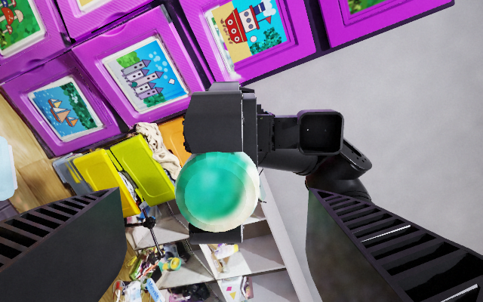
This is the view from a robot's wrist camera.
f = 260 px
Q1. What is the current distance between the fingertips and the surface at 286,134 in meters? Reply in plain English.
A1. Around 0.209 m to the surface at 286,134.

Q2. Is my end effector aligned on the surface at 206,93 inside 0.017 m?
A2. No

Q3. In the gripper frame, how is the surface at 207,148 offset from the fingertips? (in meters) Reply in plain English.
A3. You'd move 0.006 m to the left, 0.018 m up and 0.026 m forward.

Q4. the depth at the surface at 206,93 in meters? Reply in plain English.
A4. About 0.143 m from the camera.

